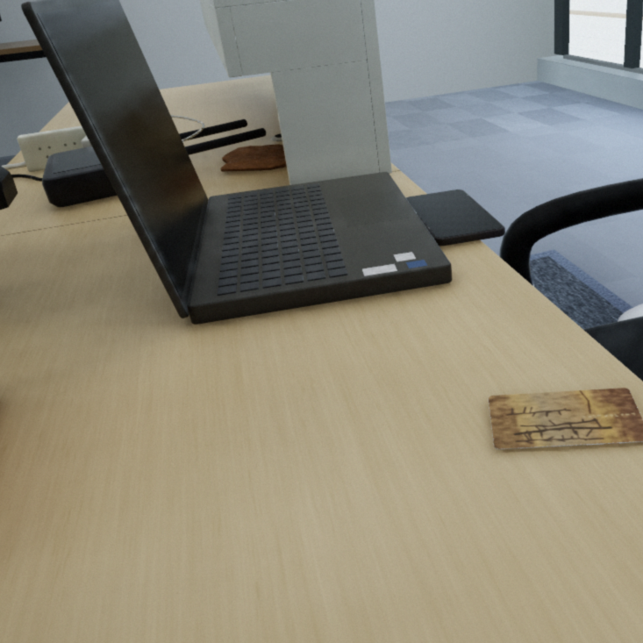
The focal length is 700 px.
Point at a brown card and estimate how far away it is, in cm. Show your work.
Location: (603, 407)
Opposite edges: (491, 423), (640, 414)
Apparent size = √((640 − 491)² + (423 − 414)²) = 149 px
Real size ≈ 8.5 cm
Distance = focal length × real size ÷ apparent size = 700 × 8.5 ÷ 149 = 39.9 cm
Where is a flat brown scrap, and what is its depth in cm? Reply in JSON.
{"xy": [275, 159], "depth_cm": 102.0}
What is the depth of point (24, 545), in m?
0.358
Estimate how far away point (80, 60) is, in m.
0.516
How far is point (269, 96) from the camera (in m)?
1.605
